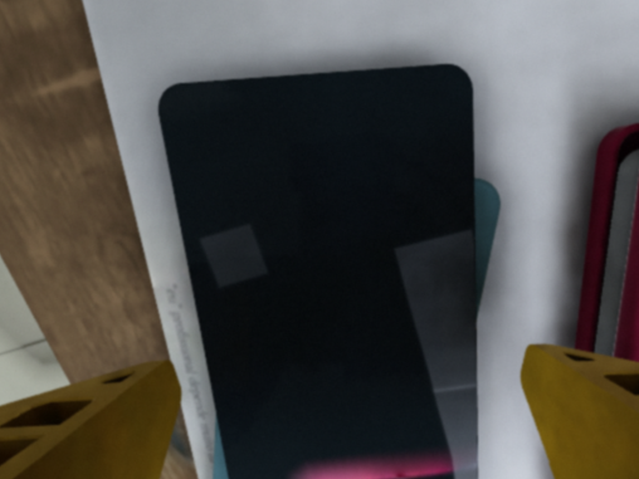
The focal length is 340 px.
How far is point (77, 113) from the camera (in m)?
0.12
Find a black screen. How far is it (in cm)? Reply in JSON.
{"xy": [341, 420], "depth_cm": 10.6}
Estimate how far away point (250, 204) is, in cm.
9.2
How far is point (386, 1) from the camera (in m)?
0.10
